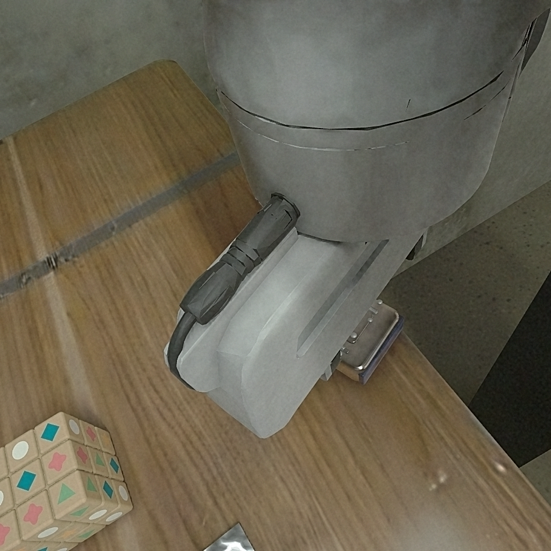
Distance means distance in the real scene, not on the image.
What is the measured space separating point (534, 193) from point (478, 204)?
10.19 inches

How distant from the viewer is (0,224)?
44.8 centimetres

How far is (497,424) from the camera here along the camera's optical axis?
84.9 centimetres

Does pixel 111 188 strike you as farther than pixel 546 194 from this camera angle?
No

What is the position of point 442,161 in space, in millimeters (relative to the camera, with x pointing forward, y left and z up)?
(117, -44, 30)

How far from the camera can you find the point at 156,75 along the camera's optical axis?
1.751ft

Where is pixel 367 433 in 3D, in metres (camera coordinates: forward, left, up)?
(0.278, -0.058, -0.098)

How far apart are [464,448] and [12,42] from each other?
0.56m

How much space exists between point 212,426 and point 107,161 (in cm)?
30.9

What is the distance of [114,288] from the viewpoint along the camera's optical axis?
377mm

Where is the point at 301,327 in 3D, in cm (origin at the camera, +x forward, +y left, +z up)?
(15.0, -0.9, -1.7)

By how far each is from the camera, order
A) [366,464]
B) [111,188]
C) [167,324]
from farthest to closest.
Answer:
[111,188] > [167,324] > [366,464]

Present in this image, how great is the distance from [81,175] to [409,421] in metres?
0.39

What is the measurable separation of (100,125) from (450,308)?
3.375 feet

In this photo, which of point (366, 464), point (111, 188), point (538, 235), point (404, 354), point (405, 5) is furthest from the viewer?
point (538, 235)

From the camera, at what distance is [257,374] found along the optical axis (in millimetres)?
139

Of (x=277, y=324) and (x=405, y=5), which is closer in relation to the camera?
(x=405, y=5)

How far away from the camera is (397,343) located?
30.4 cm

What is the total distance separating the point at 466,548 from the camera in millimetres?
238

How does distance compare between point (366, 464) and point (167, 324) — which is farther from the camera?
point (167, 324)

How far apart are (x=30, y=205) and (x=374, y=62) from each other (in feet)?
1.49

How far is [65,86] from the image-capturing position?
1.712ft

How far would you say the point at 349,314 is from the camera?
186 mm
